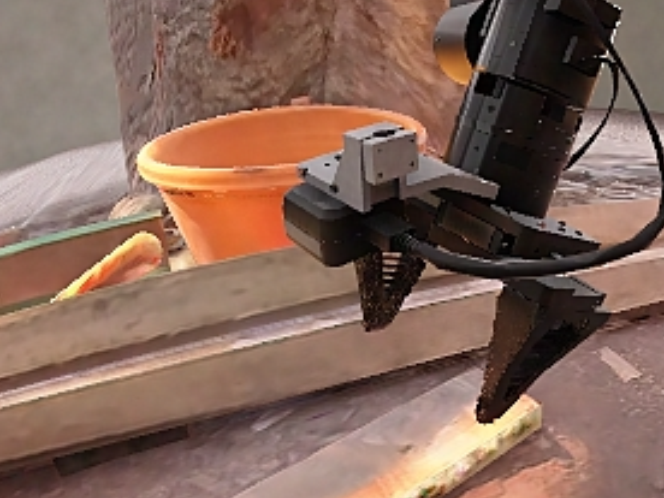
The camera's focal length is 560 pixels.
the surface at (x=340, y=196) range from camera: 21.5 cm
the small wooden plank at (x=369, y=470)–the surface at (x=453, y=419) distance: 6.6 cm
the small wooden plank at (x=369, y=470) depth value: 30.0 cm
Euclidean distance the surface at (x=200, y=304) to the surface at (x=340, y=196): 18.6 cm
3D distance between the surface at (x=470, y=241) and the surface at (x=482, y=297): 18.6 cm
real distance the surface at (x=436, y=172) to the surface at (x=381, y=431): 17.8 cm
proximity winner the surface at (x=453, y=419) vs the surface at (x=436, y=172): the surface at (x=436, y=172)
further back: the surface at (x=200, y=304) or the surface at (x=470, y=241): the surface at (x=200, y=304)
